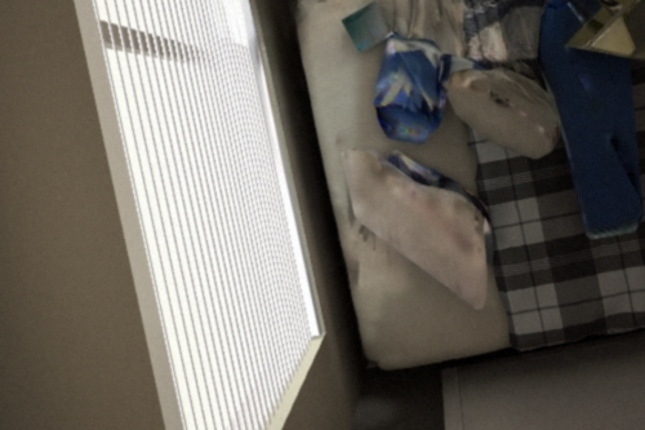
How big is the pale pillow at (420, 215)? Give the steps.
True size ≈ 56.7 cm
Endpoints: (341, 157), (486, 264)
Size in the image = √((486 − 341)² + (264 − 157)²) = 180 px
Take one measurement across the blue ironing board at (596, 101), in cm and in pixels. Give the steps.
True size ≈ 24.4 cm
Endpoints: (557, 112), (632, 92)
Size in the image = √((632 − 557)² + (112 − 92)²) = 78 px
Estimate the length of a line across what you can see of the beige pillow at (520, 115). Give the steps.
True size ≈ 38.2 cm
Endpoints: (449, 84), (559, 132)
Size in the image = √((559 − 449)² + (132 − 84)²) = 120 px
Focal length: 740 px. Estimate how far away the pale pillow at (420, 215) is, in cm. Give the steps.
Distance from the camera = focal length × true size / size in the image = 740 × 56.7 / 180 = 233.1 cm
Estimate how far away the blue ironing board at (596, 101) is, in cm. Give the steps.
Distance from the camera = focal length × true size / size in the image = 740 × 24.4 / 78 = 231.5 cm
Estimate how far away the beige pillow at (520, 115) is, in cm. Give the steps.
Distance from the camera = focal length × true size / size in the image = 740 × 38.2 / 120 = 235.6 cm
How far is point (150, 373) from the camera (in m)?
1.085
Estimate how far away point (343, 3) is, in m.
2.485
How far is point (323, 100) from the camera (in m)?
2.500
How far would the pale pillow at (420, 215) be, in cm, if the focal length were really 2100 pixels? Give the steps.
Distance from the camera = focal length × true size / size in the image = 2100 × 56.7 / 180 = 661.5 cm
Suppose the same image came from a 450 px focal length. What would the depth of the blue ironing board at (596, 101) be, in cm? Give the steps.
Distance from the camera = focal length × true size / size in the image = 450 × 24.4 / 78 = 140.8 cm
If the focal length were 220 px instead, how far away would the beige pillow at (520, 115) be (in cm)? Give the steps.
Distance from the camera = focal length × true size / size in the image = 220 × 38.2 / 120 = 70.0 cm
